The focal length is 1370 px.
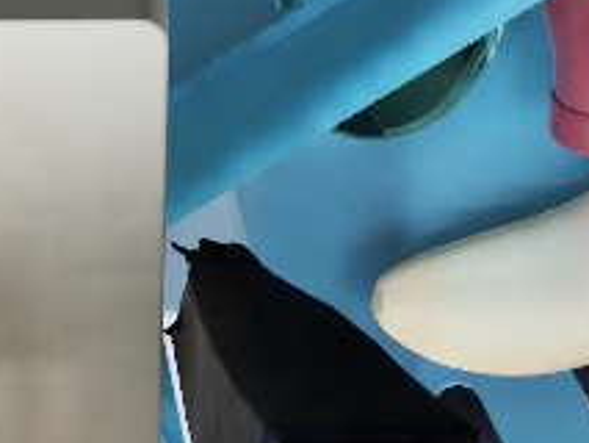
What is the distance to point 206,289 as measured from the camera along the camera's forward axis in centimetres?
9.9

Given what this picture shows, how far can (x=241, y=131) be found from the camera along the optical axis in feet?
0.45

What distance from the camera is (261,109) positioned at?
0.450 ft

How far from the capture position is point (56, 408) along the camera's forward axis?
0.356 feet

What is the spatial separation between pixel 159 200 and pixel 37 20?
0.02m

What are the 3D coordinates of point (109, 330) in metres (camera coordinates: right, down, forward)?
(-0.014, 0.008, 0.104)

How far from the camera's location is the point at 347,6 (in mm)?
141

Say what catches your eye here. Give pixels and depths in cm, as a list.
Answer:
- cream toy banana (474, 300): 28.2 cm

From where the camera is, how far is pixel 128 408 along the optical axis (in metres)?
0.11

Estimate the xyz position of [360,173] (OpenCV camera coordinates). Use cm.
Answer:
(1.4, -1.0, 29.3)

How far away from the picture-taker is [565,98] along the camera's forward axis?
0.27 meters

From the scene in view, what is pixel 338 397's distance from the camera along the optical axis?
8.5 centimetres
